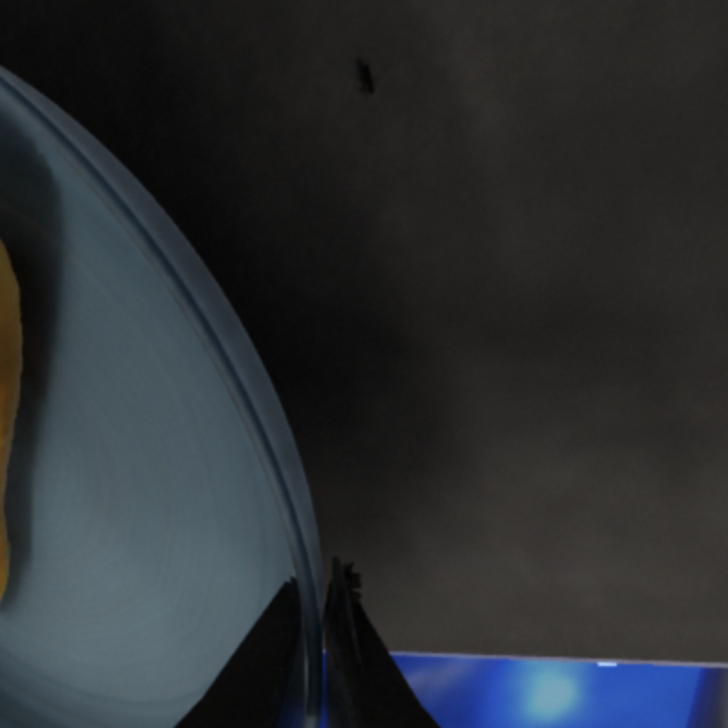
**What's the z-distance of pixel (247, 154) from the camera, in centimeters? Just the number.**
17.2

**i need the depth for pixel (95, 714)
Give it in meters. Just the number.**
0.213

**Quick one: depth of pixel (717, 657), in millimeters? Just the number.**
164

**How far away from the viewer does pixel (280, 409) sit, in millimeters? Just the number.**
132

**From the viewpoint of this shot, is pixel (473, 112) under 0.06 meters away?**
nope

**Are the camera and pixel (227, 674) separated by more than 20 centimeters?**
nope

